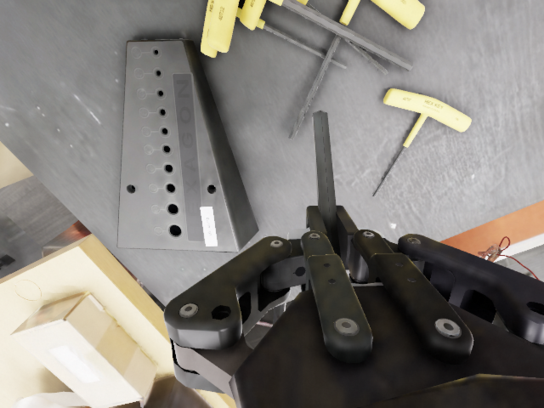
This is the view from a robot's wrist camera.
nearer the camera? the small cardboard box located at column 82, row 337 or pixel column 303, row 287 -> Pixel column 303, row 287
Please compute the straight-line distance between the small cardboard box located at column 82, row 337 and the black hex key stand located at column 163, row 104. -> 284 mm
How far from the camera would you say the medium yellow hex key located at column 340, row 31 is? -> 218 mm
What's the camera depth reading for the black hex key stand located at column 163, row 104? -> 249 mm
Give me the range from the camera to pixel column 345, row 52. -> 241 mm
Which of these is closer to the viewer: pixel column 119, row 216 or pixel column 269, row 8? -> Pixel column 269, row 8
